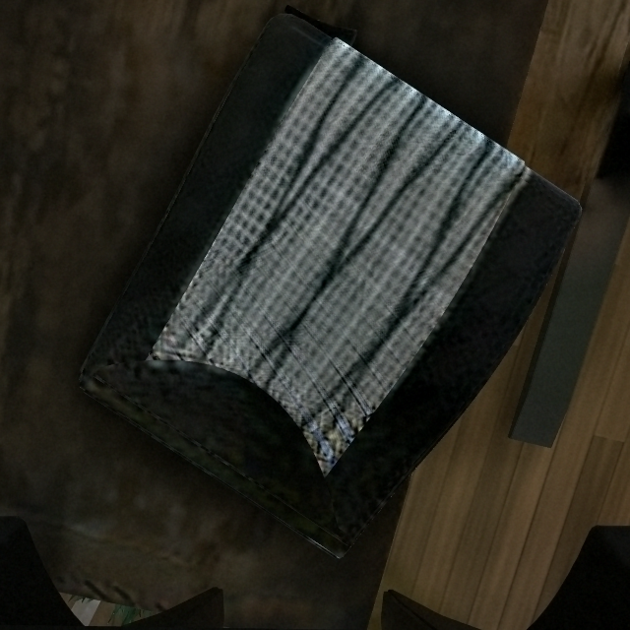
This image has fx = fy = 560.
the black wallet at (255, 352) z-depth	14.2 cm
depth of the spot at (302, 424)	14.3 cm
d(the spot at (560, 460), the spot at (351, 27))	97.7 cm
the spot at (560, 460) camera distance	97.1 cm
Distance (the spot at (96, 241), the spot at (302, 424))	7.9 cm
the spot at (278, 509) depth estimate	15.0 cm
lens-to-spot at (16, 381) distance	16.6 cm
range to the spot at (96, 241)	16.0 cm
